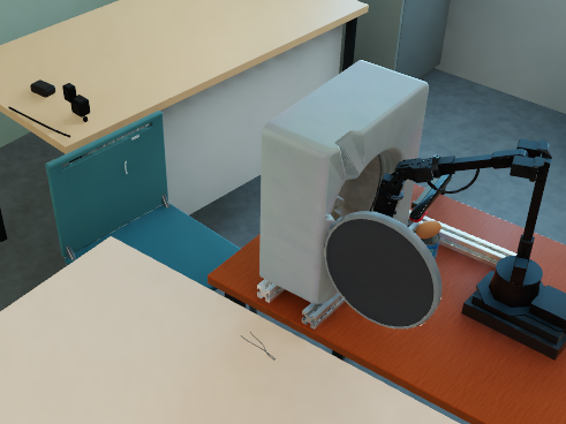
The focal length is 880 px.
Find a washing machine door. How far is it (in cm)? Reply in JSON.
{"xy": [360, 248], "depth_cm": 182.1}
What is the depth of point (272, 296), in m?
2.081
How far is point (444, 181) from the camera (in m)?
2.328
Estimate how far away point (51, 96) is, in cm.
281.5
